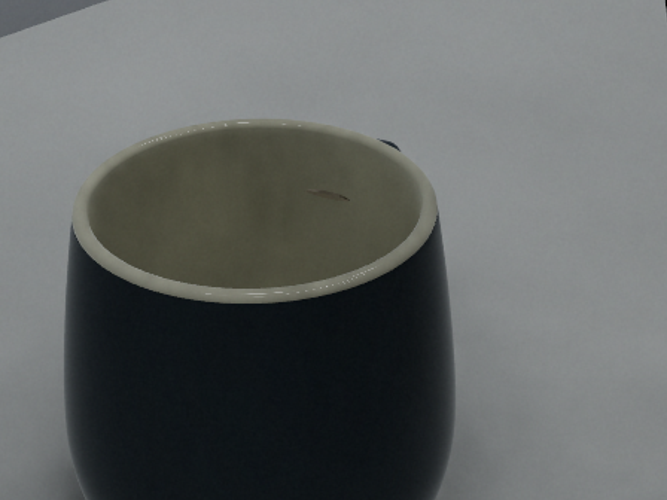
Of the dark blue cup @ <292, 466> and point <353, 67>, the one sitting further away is point <353, 67>.
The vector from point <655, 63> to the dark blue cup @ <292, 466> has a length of 0.347 m.
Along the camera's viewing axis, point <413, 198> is 0.322 m out.
